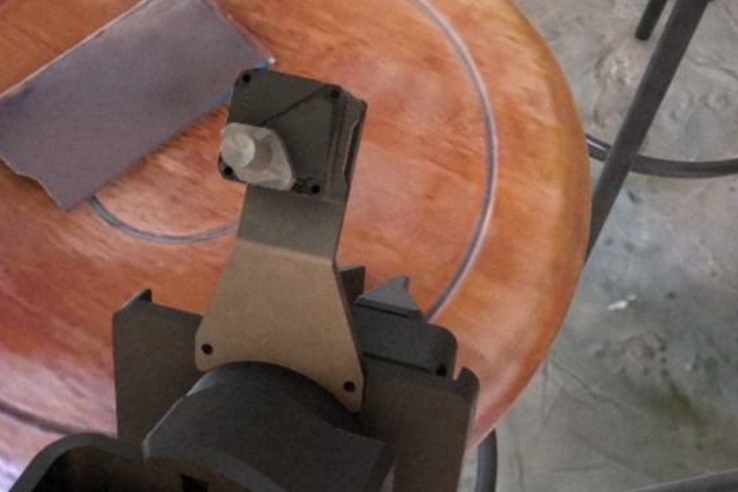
### Compute the real length of the dark rectangular sheet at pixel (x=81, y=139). (in centimeters)
11.7 cm

### Along the viewing direction, how far away is the dark rectangular sheet (centimeters)?
37.9 cm

